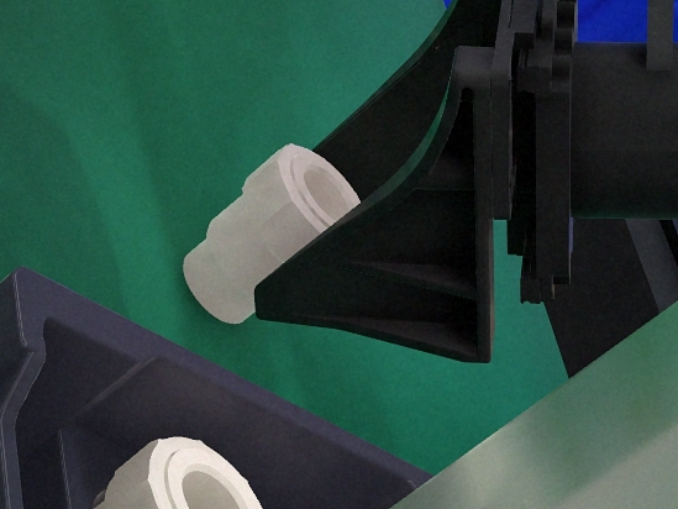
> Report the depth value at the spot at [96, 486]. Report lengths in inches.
around 23.9 in
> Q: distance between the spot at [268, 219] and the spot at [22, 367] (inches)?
around 8.7 in
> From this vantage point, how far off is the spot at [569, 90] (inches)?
around 28.4 in
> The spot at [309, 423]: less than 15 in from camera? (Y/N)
N
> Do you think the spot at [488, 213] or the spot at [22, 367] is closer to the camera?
the spot at [22, 367]
